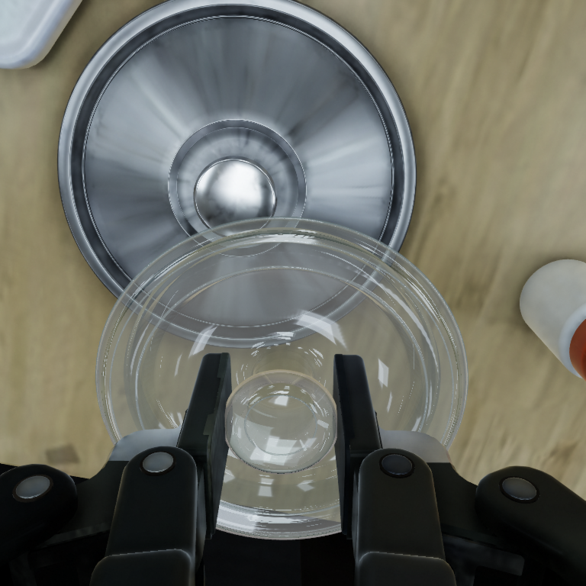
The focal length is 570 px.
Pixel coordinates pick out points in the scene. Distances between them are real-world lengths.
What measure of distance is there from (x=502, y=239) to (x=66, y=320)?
0.547 ft

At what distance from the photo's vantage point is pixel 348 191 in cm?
19.4

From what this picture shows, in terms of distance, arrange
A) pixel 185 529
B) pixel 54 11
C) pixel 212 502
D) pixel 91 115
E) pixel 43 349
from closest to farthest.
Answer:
pixel 185 529 < pixel 212 502 < pixel 54 11 < pixel 91 115 < pixel 43 349

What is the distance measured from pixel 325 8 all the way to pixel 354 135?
0.132 ft

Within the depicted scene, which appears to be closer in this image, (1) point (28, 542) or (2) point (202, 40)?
(1) point (28, 542)

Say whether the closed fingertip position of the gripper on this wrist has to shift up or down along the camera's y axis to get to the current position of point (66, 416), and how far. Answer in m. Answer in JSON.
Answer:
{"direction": "down", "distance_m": 0.027}

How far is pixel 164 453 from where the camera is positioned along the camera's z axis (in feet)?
0.312

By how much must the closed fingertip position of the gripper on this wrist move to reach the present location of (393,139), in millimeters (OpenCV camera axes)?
(36, -75, 50)

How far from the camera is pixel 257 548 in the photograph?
4.033 ft

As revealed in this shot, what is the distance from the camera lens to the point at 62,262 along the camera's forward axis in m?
0.211

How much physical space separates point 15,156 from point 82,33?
0.048 m

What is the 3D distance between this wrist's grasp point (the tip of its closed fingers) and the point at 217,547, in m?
1.216

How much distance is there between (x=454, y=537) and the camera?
0.288 feet

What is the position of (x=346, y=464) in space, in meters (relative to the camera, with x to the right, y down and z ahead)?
(0.010, 0.031, 0.103)

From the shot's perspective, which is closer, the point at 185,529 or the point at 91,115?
the point at 185,529

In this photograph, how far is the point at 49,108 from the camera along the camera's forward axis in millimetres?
191

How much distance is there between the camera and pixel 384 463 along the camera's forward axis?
0.306 ft

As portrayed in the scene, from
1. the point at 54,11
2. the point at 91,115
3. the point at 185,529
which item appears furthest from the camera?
the point at 91,115

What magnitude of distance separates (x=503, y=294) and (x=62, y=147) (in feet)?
0.542

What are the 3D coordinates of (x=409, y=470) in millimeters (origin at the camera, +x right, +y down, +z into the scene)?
(19, 28, 92)

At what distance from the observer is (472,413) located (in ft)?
0.776

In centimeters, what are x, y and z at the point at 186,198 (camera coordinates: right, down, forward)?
(-3.6, -3.2, 19.2)

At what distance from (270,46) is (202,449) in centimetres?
13.0

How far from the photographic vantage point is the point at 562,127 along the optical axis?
19.5 cm

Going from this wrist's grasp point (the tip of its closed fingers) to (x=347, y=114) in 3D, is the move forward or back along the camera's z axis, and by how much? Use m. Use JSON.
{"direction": "forward", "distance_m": 0.046}

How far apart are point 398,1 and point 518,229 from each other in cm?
8.9
